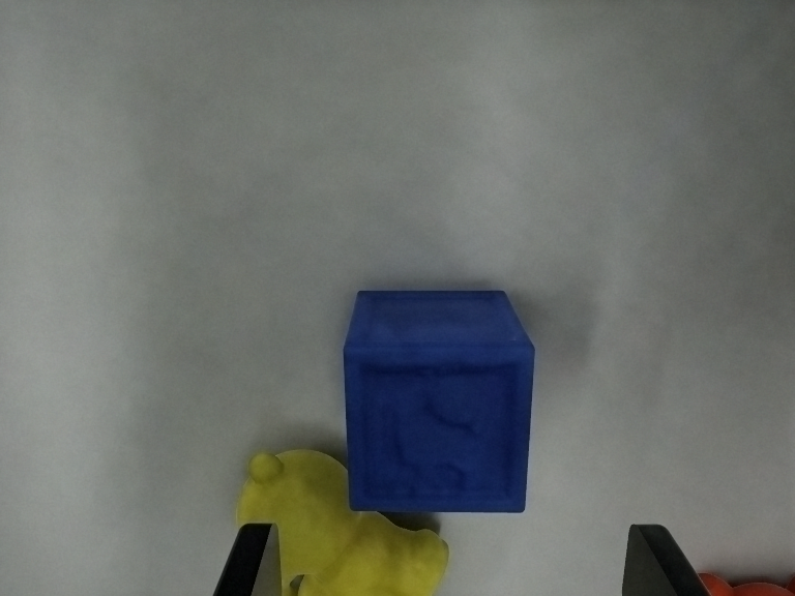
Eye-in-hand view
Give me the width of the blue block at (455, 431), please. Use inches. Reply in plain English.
To fit around the blue block at (455, 431), the fingers should spread 2.1 inches.
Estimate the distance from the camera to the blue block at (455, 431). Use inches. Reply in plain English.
From the viewpoint of this photo, the blue block at (455, 431) is 7.0 inches away.
